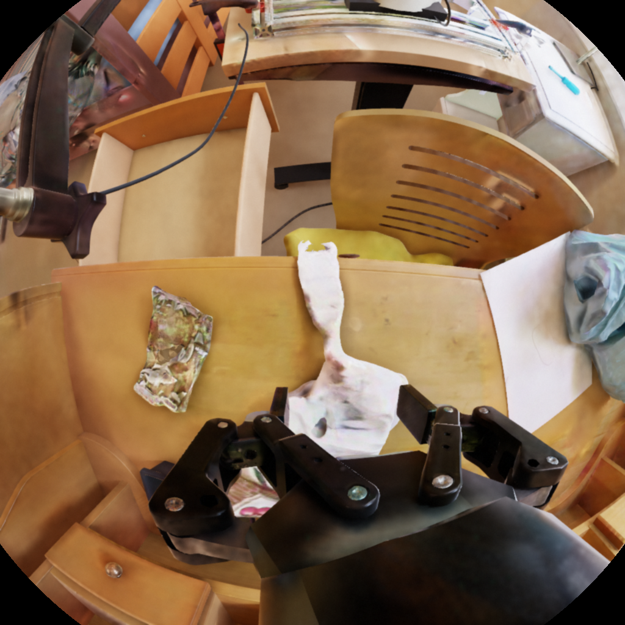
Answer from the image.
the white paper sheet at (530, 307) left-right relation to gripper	right
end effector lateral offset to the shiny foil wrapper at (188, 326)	left 154 mm
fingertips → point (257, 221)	343 mm
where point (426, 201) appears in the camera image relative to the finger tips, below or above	above
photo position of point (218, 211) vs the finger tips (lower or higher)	higher
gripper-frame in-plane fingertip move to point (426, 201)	right 185 mm / up 210 mm
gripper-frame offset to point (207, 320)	left 128 mm / up 30 mm / forward 127 mm
